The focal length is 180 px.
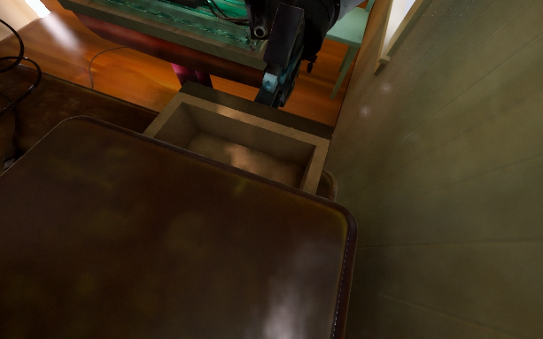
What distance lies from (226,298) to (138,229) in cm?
6.6

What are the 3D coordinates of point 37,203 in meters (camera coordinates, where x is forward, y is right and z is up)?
(0.113, -0.144, -0.021)

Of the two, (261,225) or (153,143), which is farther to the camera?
(153,143)

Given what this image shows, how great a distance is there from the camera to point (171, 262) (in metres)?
0.104

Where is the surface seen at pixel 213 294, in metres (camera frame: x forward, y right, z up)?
(0.098, -0.031, -0.068)

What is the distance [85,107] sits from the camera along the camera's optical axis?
0.291 metres

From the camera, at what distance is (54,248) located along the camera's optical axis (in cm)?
10.3

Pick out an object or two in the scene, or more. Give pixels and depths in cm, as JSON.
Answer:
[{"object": "black cable", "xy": [10, 152], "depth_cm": 24.1}]

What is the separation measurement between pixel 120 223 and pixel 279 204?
0.099m

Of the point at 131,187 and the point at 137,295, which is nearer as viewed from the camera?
the point at 137,295

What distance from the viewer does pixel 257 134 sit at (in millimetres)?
207

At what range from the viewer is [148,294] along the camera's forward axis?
3.81 inches

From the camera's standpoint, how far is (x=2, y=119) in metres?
0.273

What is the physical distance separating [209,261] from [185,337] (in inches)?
1.37

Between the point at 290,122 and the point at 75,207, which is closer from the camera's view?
the point at 75,207

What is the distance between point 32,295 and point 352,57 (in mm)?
1511

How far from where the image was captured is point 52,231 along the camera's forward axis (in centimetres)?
10.7

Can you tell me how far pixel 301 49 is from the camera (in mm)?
237
